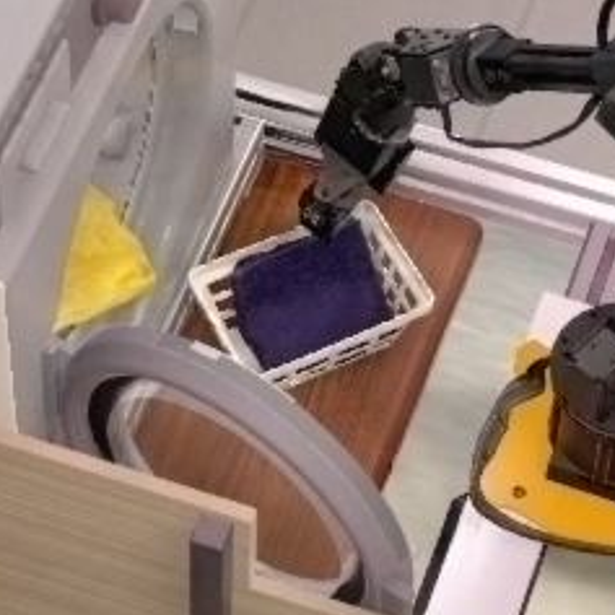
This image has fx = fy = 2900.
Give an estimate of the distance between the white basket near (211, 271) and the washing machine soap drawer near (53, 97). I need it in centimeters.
41 centimeters
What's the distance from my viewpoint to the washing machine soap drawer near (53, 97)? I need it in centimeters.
161 centimeters
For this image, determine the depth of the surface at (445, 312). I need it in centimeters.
206 centimeters
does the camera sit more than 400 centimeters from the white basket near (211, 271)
no
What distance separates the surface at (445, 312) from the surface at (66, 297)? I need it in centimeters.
29 centimeters
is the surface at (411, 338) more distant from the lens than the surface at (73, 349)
yes
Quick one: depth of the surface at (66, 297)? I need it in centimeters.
191 centimeters
